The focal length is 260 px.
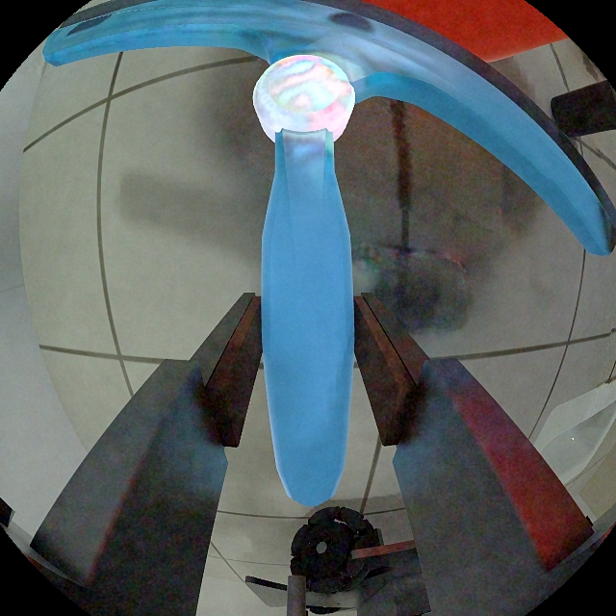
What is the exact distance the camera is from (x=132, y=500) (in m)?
0.01

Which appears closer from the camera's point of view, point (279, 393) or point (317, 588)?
point (279, 393)

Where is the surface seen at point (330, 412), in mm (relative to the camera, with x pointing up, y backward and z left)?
(-34, -80, -7)

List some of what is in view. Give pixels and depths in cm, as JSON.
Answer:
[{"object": "blue plastic squeegee", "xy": [304, 236], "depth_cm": 6.5}]

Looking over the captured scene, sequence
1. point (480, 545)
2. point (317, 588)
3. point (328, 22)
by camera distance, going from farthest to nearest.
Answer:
1. point (317, 588)
2. point (328, 22)
3. point (480, 545)

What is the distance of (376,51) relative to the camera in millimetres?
49

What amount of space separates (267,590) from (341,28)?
1.689 ft

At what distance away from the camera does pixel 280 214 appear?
63 mm

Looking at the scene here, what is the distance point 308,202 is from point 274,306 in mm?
29

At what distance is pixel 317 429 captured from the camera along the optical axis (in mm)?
82

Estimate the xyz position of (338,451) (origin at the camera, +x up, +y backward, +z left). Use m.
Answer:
(-0.053, -0.086, -0.011)

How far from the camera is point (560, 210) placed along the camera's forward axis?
0.222ft

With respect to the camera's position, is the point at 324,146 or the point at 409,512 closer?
the point at 409,512

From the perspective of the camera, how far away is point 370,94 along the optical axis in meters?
0.06

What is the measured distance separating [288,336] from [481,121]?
0.09 metres

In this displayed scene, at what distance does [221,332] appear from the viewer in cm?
5.5

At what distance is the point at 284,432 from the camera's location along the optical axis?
82 millimetres

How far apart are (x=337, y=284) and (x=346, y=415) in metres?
0.04
